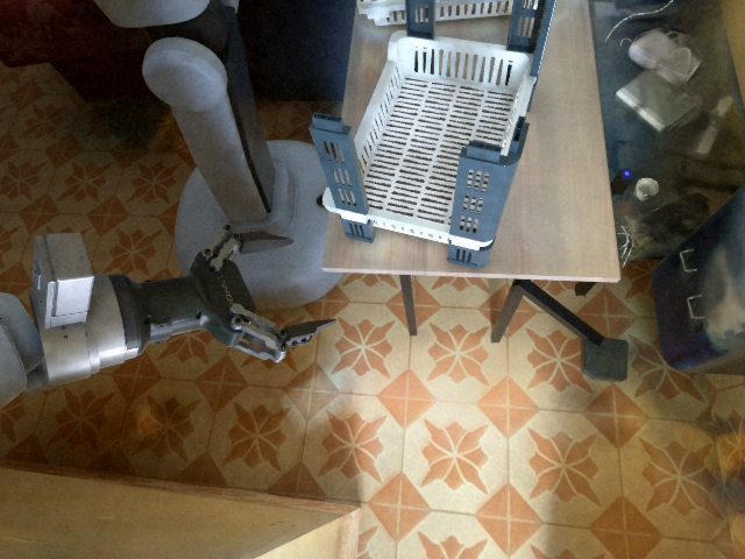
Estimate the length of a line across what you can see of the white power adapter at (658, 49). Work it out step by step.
True span ≈ 18.1 cm
Edge pixels: (635, 38), (697, 68)
Apparent span = √((697 − 635)² + (68 − 38)²) = 69 px
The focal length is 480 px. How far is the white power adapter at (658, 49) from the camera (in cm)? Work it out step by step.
Distance = focal length × true span ÷ apparent span = 480 × 18.1 ÷ 69 = 125.9 cm
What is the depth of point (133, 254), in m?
1.80
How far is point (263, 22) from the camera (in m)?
1.64
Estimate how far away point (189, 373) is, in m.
1.60
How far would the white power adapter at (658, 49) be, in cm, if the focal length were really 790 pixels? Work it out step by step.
Distance = focal length × true span ÷ apparent span = 790 × 18.1 ÷ 69 = 207.2 cm
